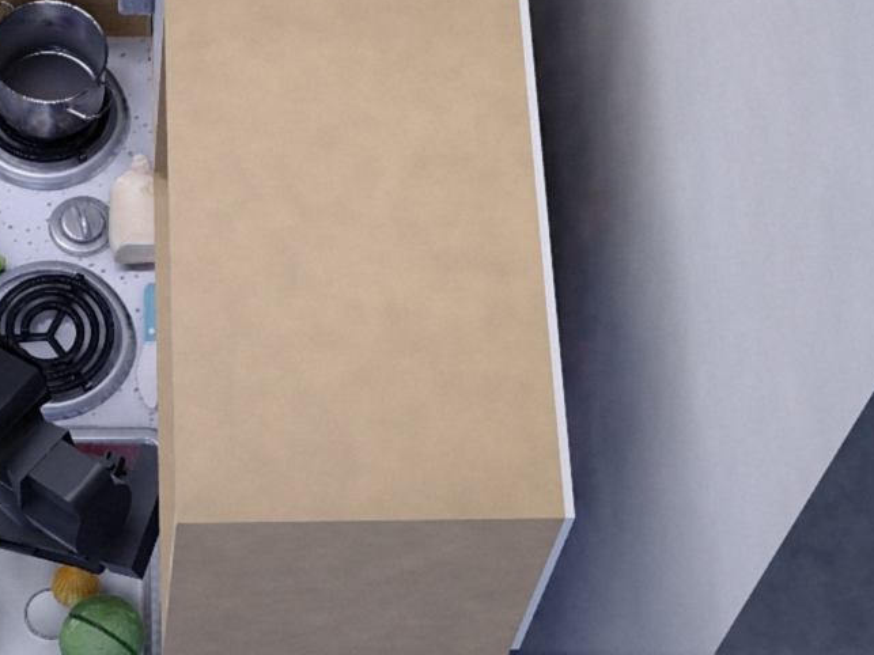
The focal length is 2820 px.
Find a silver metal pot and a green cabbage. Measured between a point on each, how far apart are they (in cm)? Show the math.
Silver metal pot: at (59, 76), depth ~ 228.1 cm
Green cabbage: at (114, 618), depth ~ 210.7 cm
Difference in the image plane ~ 42.2 cm
Depth difference = 228.1 - 210.7 = 17.4 cm
Total distance = sqrt(difference in the image plane**2 + depth difference**2) = sqrt(42.2**2 + 17.4**2) = 45.6 cm
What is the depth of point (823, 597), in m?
2.837
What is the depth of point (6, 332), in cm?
217.4
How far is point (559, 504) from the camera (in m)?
1.505
